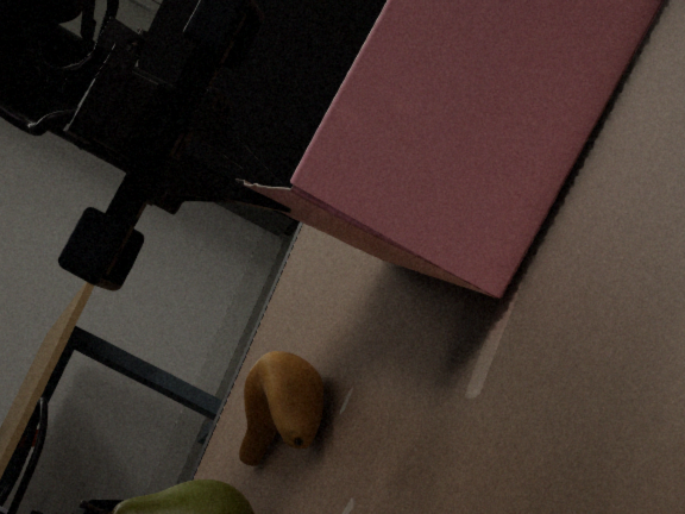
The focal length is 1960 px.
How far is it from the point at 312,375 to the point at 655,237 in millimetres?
459

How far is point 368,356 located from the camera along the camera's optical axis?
1.168 meters

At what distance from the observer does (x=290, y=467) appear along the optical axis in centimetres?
121.6

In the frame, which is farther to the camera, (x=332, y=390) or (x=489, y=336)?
(x=332, y=390)

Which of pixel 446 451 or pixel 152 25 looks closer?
pixel 446 451

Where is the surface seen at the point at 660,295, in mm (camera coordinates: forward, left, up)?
(752, -122, -15)

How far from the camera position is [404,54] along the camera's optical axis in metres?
0.922

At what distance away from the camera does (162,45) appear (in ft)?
7.493

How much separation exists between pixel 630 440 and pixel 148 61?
1627 millimetres

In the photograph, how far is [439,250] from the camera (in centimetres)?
93.1

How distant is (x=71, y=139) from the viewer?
110.1cm

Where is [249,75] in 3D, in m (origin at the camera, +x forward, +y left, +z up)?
(2.292, 0.109, 0.212)

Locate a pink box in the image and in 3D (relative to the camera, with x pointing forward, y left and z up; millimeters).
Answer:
[476,89], at (928, -63, 79)

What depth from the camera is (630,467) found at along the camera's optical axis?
2.278ft

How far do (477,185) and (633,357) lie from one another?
20.4cm

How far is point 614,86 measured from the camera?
940 mm

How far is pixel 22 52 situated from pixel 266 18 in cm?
122.9

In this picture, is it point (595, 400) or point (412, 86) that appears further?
point (412, 86)
